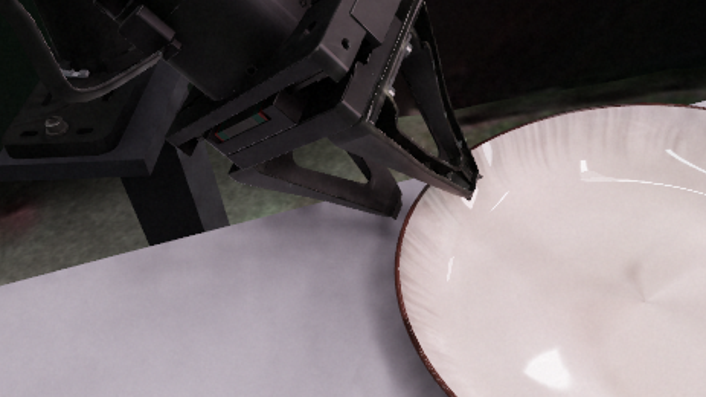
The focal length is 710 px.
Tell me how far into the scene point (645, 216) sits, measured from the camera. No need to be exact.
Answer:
Somewhere near 31 cm.
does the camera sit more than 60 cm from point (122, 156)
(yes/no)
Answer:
No
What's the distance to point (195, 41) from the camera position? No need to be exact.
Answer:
Roughly 23 cm.
